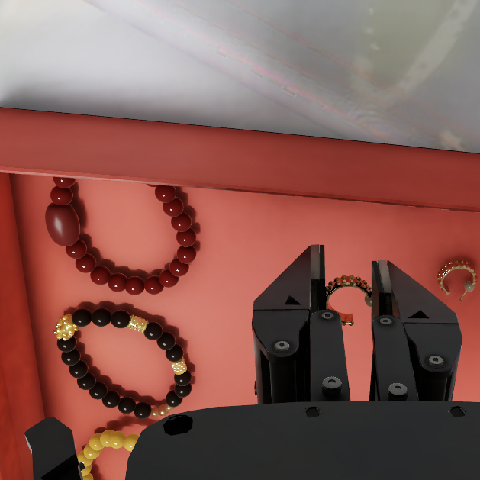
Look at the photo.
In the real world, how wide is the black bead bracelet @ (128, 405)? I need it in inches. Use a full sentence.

The real width of the black bead bracelet @ (128, 405) is roughly 2.6 inches.

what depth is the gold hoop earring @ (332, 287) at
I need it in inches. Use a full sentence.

The gold hoop earring @ (332, 287) has a depth from the camera of 7.8 inches.

